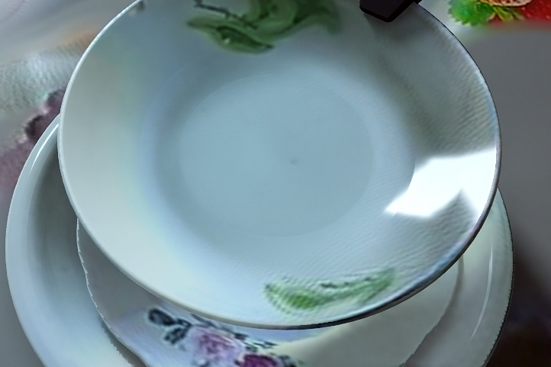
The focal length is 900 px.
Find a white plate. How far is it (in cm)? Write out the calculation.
Pixel: (264, 173)
Edge pixels: (57, 145), (502, 145)
Apparent span = 502 − 57 = 445 px
Physical span ≈ 16.3 cm
Distance = focal length × physical span ÷ apparent span = 900 × 16.3 ÷ 445 = 33.0 cm
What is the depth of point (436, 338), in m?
0.358
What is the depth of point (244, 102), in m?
0.368
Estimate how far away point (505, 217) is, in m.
0.380
